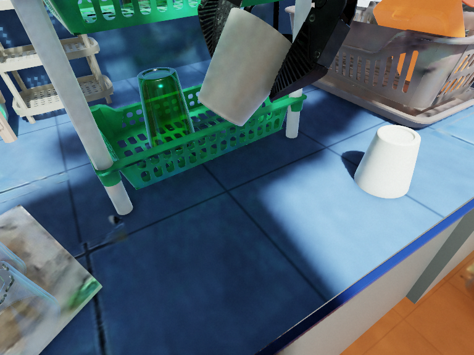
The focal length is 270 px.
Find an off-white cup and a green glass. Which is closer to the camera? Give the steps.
Off-white cup: at (252, 44), depth ≈ 21.3 cm
Green glass: at (160, 120), depth ≈ 41.2 cm
Depths: 21.3 < 41.2
Closer to the camera: off-white cup
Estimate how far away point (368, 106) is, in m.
0.563
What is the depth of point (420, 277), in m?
1.030
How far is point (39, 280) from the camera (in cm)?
29.6
